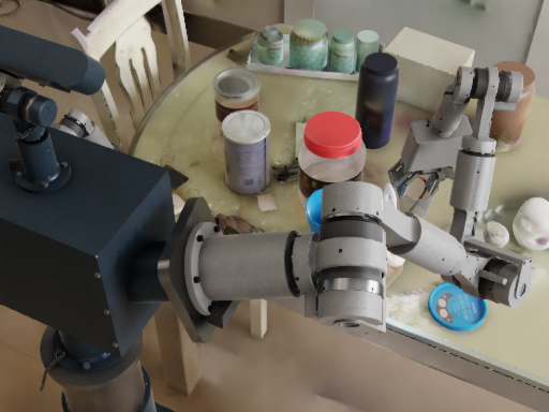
the large teal jar at 313,37 distance from viewpoint:
201 centimetres.
camera range to the large clear jar at 325,132:
163 centimetres.
the black container at 375,136 distance from lens:
186 centimetres.
depth of the slim teal jar at 344,35:
201 centimetres.
the white wooden chair at 130,27 depth value:
205 centimetres.
point 307,366 rearward offset from point 370,59:
61 centimetres.
